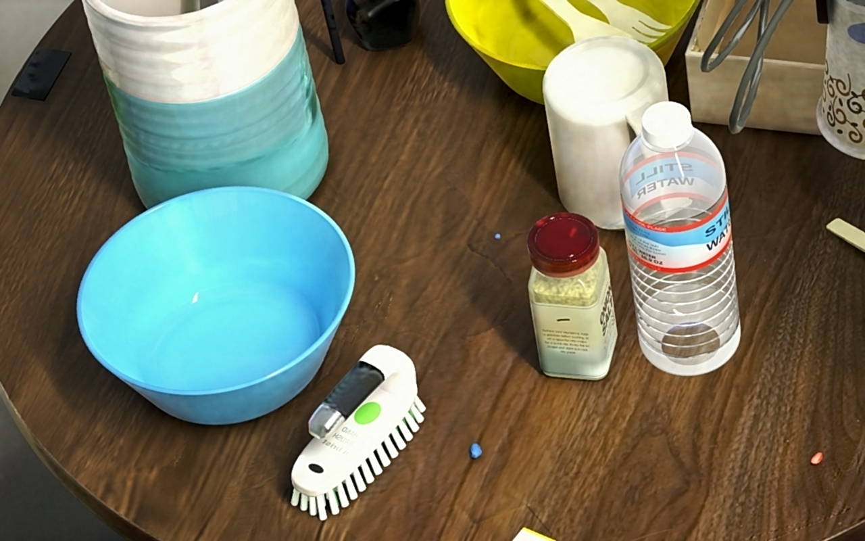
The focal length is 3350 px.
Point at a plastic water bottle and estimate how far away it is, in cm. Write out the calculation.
Pixel: (674, 290)
Endpoints: (628, 257), (732, 245)
Size in the image = √((732 − 628)² + (257 − 245)²) = 105 px
True size ≈ 6.3 cm
Depth = focal length × true size ÷ size in the image = 3350 × 6.3 ÷ 105 = 201.0 cm
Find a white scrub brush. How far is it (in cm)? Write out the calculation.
Pixel: (347, 431)
Endpoints: (291, 504), (414, 367)
Size in the image = √((414 − 291)² + (504 − 367)²) = 184 px
True size ≈ 11.2 cm
Depth = focal length × true size ÷ size in the image = 3350 × 11.2 ÷ 184 = 203.9 cm
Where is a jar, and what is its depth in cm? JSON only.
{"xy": [582, 329], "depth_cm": 204.0}
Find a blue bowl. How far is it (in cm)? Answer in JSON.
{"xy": [261, 310], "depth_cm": 215.0}
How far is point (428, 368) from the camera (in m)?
2.102
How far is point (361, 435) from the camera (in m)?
2.032
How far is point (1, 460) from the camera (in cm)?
306.2
